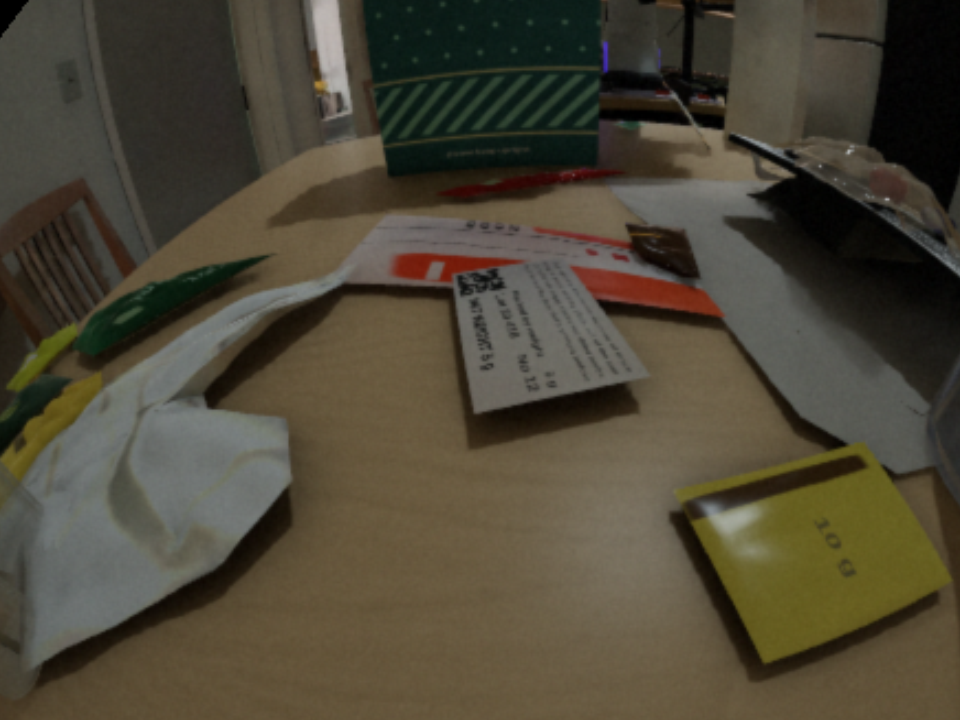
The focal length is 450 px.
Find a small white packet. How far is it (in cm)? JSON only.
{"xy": [560, 337], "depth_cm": 16.0}
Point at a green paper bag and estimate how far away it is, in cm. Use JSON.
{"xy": [527, 20], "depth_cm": 28.4}
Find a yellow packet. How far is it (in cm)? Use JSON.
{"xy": [859, 562], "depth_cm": 9.1}
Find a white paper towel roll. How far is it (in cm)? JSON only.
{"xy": [780, 60], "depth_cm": 40.7}
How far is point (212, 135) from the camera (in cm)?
123.8
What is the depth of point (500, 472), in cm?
13.2
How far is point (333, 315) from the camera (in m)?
0.202
